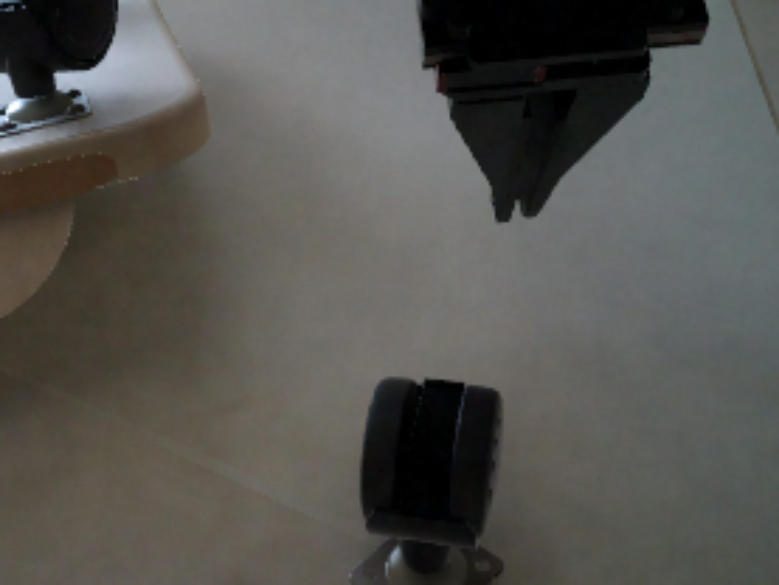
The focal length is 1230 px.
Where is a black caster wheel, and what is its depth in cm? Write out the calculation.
Pixel: (423, 493)
Edges: (360, 500), (491, 512)
Apparent size = √((491 − 360)² + (512 − 500)²) = 132 px
True size ≈ 3.5 cm
Depth = focal length × true size ÷ apparent size = 1230 × 3.5 ÷ 132 = 32.6 cm
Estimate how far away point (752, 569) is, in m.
0.34
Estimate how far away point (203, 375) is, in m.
0.44
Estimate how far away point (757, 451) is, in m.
0.38
